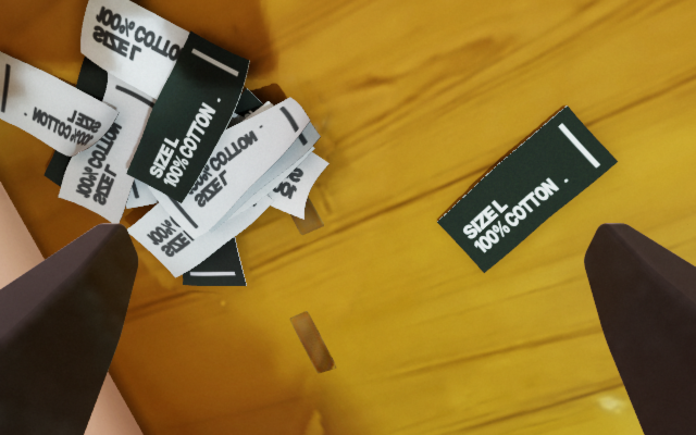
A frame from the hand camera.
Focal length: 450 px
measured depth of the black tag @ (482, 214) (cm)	25
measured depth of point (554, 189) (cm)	24
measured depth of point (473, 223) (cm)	26
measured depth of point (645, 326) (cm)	7
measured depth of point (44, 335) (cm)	6
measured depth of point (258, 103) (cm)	25
